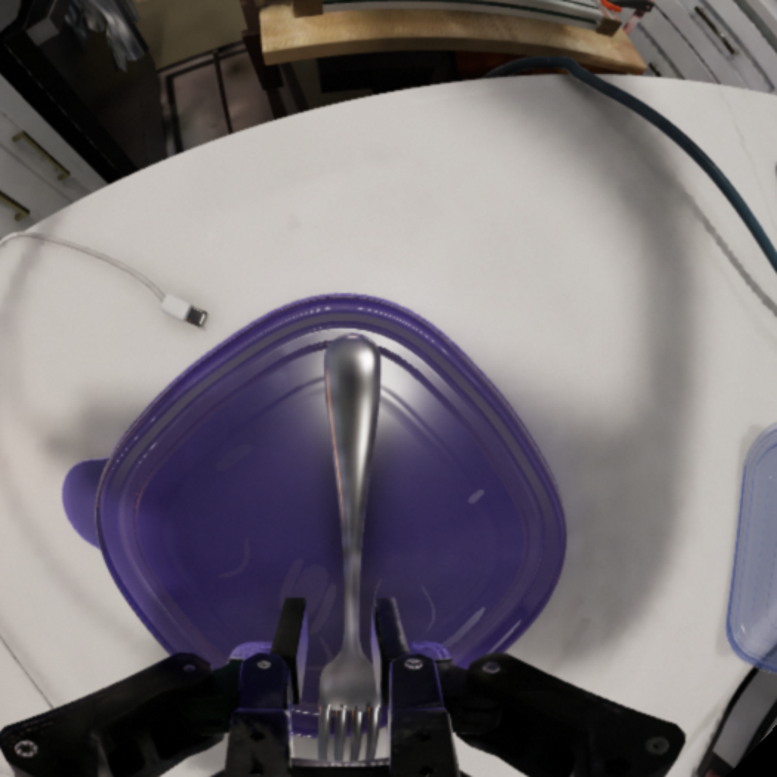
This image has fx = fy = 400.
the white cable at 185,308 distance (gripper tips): 128 millimetres.
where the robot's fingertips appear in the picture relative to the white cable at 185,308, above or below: Below.
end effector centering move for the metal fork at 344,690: Right 2 millimetres, down 42 millimetres.
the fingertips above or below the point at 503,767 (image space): Above.
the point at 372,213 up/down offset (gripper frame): Up 153 millimetres.
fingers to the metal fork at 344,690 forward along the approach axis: 5 millimetres.
